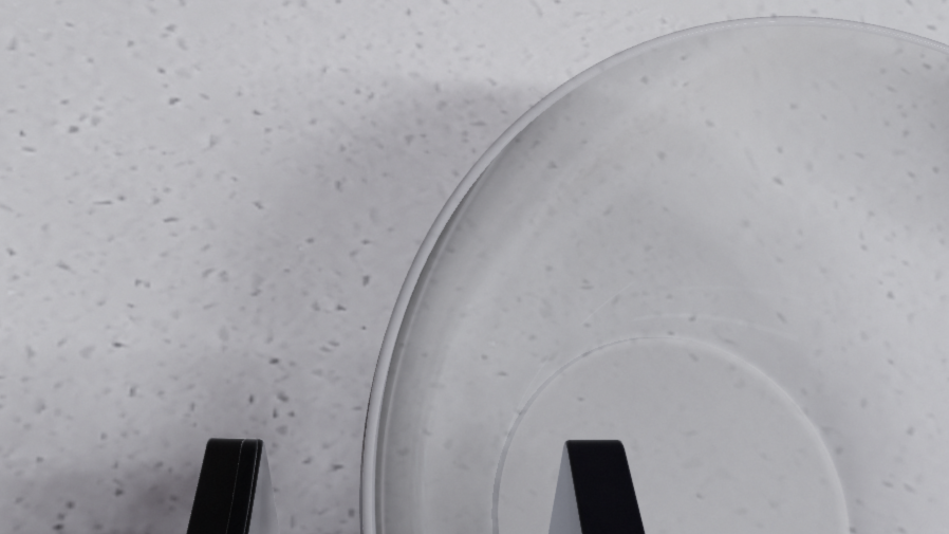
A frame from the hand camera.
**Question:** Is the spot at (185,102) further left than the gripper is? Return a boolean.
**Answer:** True

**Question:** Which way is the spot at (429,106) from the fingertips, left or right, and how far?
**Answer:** Right 0.5cm

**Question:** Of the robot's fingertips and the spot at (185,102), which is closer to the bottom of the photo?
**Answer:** The robot's fingertips

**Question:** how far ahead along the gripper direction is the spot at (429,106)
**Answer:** ~16.7cm

